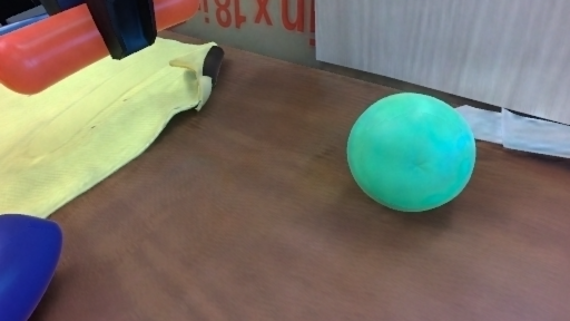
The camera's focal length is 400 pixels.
Find the distance between the green toy at pixel <386, 162> and the camera.
about 12.2 centimeters

Find the real distance, not the image one, between the green toy at pixel <386, 162> and point <541, 44>.
about 9.2 centimeters

Report the depth value at point <382, 74>.
about 22.1 centimeters

Point <382, 74> to point <479, 207>, how far?
about 10.4 centimeters

the camera and point <556, 167> more than 30 centimeters apart? Reply YES or NO.
NO

Point <413, 275> from point <92, 285>, distance?
about 11.1 centimeters

Which of point <94, 25> or point <413, 275> is the shorter distance from the camera?
point <413, 275>

Distance of point <94, 25> relative to point <556, 167>?
about 20.1 centimeters

